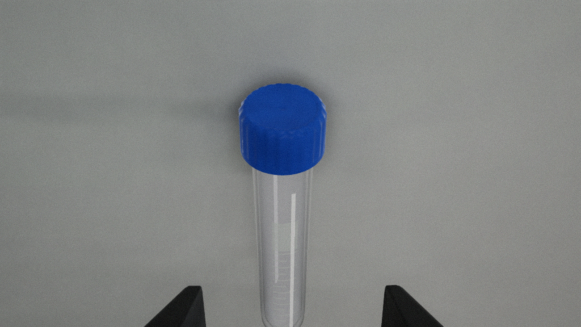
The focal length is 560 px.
the spot at pixel (311, 91) depth from viewpoint: 5.4 inches
the spot at pixel (247, 159) camera depth: 5.4 inches
the spot at pixel (313, 159) depth (from camera): 5.3 inches
farthest of the spot at pixel (320, 126) and the spot at pixel (434, 319): the spot at pixel (320, 126)
the spot at pixel (311, 91) to the spot at pixel (272, 99) straight line: 0.4 inches
